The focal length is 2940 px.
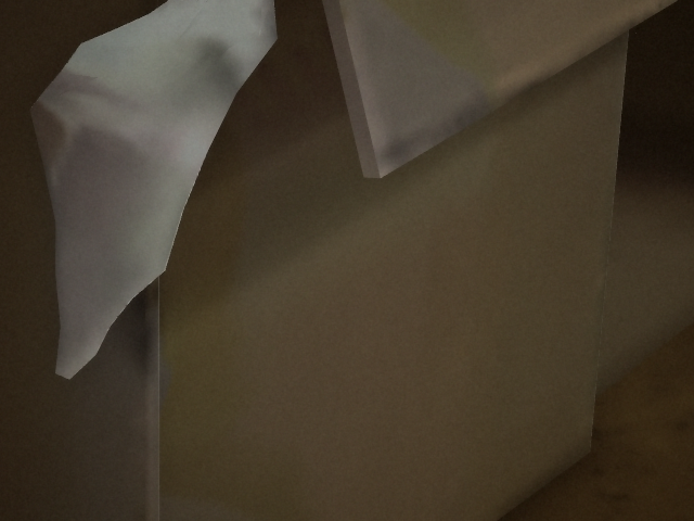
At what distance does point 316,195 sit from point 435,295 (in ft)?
0.210

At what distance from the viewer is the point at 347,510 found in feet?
2.252

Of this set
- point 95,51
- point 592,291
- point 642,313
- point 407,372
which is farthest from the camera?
point 642,313

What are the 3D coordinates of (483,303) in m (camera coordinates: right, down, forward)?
(0.033, 0.010, 0.703)

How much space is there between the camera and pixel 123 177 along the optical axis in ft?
1.802

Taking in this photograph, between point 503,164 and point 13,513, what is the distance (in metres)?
0.142

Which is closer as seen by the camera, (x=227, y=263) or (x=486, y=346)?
(x=227, y=263)

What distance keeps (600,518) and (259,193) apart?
0.590 feet

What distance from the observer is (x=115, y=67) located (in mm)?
532

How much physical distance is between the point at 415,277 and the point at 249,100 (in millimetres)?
91

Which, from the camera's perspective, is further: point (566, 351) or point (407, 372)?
point (566, 351)

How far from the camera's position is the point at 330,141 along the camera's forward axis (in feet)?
2.060

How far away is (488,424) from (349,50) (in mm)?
204

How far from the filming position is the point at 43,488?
2.075ft

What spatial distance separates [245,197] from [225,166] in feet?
0.039

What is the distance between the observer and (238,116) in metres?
0.598

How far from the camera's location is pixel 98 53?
529 millimetres

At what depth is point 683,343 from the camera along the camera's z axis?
2.686ft

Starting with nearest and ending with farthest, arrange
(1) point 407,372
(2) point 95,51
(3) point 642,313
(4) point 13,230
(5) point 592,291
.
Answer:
1. (2) point 95,51
2. (4) point 13,230
3. (1) point 407,372
4. (5) point 592,291
5. (3) point 642,313

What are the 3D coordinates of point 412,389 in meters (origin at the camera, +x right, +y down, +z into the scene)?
(0.015, 0.030, 0.691)

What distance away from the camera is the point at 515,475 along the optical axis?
74.6cm

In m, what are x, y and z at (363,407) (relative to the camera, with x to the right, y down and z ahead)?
(0.004, 0.034, 0.676)

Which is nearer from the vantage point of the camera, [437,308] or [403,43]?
[403,43]
